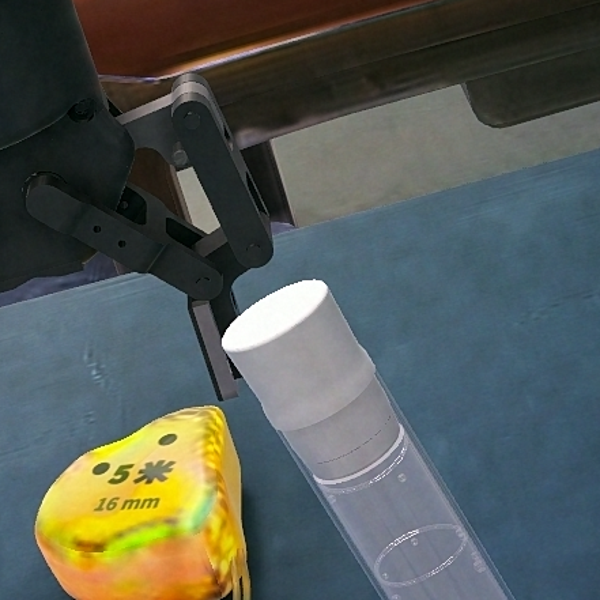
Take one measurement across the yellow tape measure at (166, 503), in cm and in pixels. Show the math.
Actual size ≈ 6.8 cm
Edge pixels: (42, 503), (240, 503)
Size in the image = 240 - 42 = 198 px
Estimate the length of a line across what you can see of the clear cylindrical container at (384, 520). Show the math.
Actual size ≈ 2.0 cm
Edge pixels: (347, 543), (444, 484)
Size in the image = √((444 - 347)² + (543 - 484)²) = 114 px
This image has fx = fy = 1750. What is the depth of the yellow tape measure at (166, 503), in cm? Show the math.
Depth = focal length × actual size / size in the image = 1750 × 6.8 / 198 = 60.1 cm
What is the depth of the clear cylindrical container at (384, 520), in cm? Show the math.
Depth = focal length × actual size / size in the image = 1750 × 2.0 / 114 = 30.7 cm
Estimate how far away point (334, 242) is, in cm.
78.6
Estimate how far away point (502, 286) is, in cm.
70.5
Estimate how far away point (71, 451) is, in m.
0.70
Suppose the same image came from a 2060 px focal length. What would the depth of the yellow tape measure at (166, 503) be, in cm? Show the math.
Depth = focal length × actual size / size in the image = 2060 × 6.8 / 198 = 70.7 cm
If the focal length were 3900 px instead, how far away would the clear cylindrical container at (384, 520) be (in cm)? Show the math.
Depth = focal length × actual size / size in the image = 3900 × 2.0 / 114 = 68.4 cm
